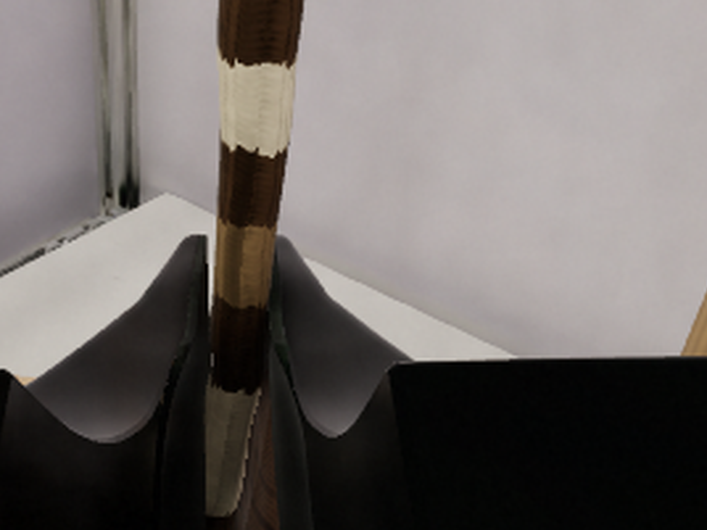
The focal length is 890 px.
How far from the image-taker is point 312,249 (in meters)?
0.751

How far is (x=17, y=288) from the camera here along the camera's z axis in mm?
651

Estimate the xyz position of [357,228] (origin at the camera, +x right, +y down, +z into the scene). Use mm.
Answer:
(1, -29, 715)

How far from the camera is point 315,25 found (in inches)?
25.81

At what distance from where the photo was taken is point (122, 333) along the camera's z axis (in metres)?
0.097

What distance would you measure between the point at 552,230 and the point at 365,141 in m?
0.151

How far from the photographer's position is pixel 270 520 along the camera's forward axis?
0.545 ft

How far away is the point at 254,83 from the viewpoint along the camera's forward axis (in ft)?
0.306

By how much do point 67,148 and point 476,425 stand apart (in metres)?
0.796

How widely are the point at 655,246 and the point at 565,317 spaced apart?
0.086m

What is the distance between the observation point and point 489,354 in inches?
25.85

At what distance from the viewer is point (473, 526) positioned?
0.103ft

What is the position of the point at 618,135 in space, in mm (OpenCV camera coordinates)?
(160, -79, 575)

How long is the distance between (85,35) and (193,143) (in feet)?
0.428

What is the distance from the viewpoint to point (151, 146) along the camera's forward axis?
2.638 ft

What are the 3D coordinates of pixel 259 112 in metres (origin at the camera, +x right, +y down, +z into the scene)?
(-0.010, -0.016, 0.095)

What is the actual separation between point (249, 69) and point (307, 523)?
0.158 ft

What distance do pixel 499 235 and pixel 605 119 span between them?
0.374 ft
